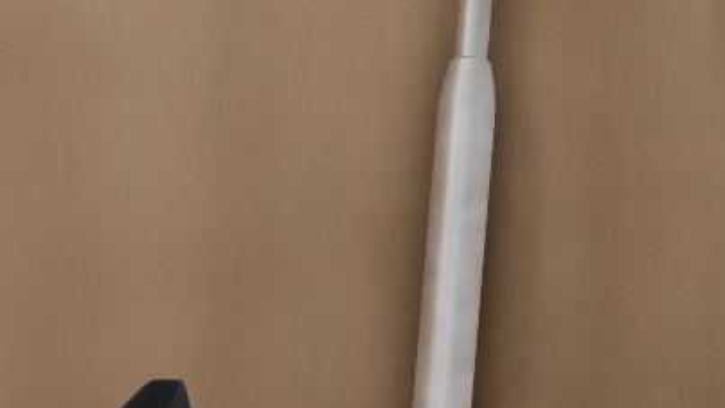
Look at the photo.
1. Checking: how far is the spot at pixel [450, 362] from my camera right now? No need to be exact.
8 in or so.
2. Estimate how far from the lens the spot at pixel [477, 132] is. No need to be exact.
That's 8 in.
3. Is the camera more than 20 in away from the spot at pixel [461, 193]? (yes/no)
No
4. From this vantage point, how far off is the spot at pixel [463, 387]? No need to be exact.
I'd estimate 8 in.
